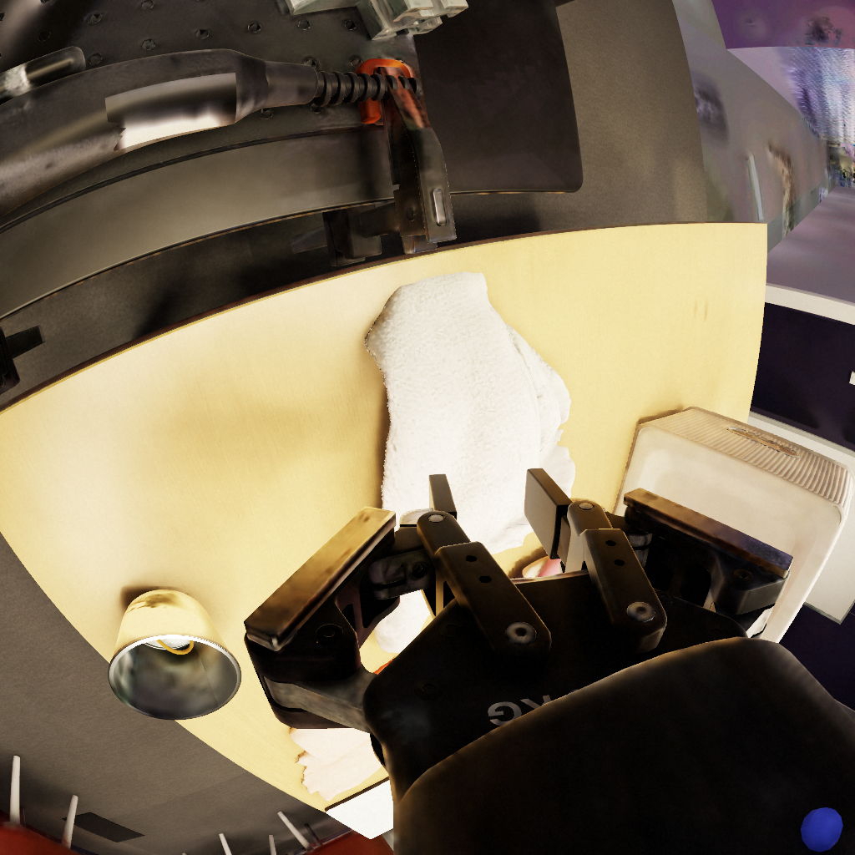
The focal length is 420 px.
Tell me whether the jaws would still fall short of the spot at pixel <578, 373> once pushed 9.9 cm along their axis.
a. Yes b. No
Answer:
a
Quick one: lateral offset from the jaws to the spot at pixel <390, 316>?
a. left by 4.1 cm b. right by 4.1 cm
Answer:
a
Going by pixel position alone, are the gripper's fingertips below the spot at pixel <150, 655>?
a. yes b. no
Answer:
b
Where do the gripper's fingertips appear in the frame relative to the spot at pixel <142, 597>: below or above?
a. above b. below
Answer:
a
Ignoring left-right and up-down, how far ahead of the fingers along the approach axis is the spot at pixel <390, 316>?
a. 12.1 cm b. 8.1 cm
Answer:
b
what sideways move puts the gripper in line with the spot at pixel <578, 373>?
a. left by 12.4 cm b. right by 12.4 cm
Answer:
b
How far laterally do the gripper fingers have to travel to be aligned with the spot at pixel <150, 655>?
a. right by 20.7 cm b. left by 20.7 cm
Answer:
b
